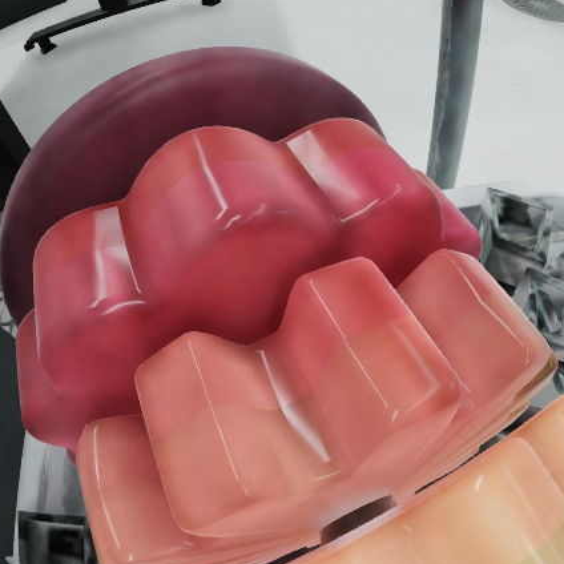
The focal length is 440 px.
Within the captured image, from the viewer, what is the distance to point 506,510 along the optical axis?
47 millimetres

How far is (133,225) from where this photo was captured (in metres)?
0.083

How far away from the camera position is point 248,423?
2.45 inches

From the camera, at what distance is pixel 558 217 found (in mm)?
200

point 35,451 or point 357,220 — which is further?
point 35,451

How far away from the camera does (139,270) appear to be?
0.077 metres

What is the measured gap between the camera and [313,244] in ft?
0.260

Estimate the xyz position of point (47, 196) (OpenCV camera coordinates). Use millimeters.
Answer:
(-61, -22, 101)

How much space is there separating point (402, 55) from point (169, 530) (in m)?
0.886

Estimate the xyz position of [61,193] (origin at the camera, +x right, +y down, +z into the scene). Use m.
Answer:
(-0.058, -0.023, 0.103)

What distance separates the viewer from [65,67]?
0.962 metres

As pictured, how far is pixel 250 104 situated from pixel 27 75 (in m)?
1.256

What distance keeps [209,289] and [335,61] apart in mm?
820

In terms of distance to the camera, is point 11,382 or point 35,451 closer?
point 35,451

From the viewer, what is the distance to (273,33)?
0.870 metres

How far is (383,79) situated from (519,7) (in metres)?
0.586

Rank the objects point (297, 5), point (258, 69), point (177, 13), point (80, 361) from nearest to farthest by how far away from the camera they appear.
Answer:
point (80, 361), point (258, 69), point (297, 5), point (177, 13)
